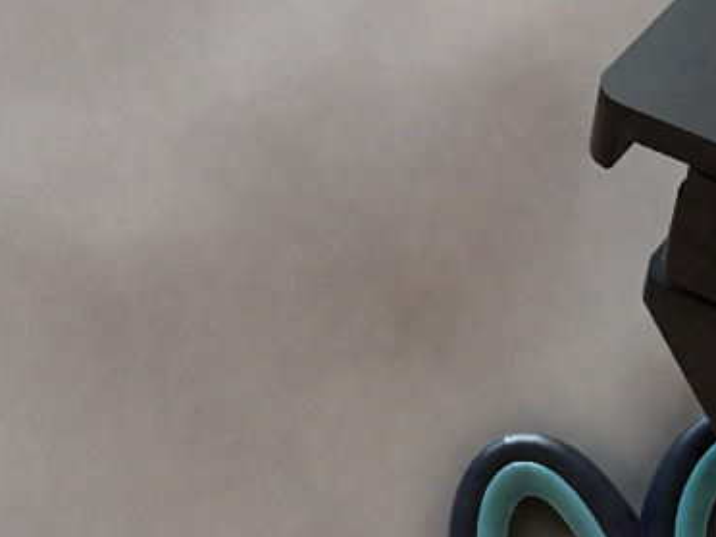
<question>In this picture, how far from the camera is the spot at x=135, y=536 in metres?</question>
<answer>0.390</answer>
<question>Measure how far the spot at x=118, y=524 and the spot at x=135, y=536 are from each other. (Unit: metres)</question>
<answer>0.005</answer>
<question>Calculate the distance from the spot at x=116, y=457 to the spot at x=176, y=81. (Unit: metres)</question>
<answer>0.100</answer>
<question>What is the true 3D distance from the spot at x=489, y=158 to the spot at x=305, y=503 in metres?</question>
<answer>0.091</answer>
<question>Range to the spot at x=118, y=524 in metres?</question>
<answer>0.392</answer>
